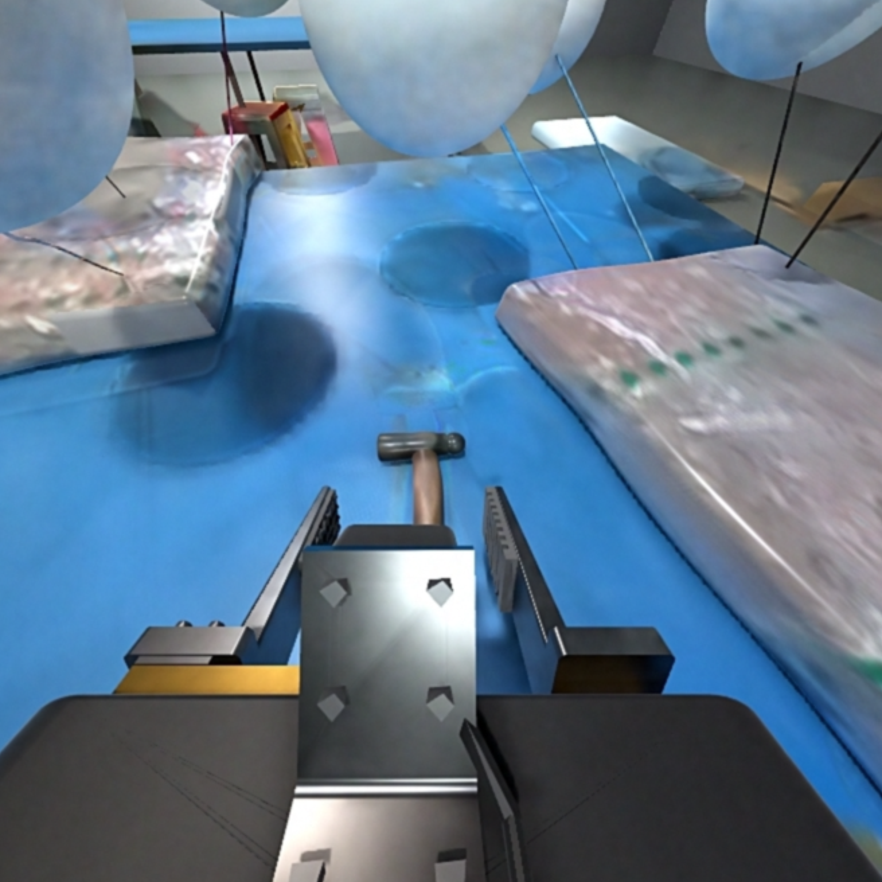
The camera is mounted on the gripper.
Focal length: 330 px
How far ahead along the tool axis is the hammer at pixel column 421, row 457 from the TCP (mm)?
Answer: 113 millimetres.
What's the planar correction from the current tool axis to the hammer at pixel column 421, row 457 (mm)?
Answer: 2 millimetres right, 42 millimetres down.
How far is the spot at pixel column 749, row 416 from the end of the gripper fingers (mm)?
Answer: 272 millimetres.
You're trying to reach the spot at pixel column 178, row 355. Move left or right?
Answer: Left.
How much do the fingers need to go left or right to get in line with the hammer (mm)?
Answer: 2 millimetres right.
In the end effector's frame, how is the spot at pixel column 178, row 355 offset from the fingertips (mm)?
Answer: 269 millimetres left, 13 millimetres up, 237 millimetres forward.
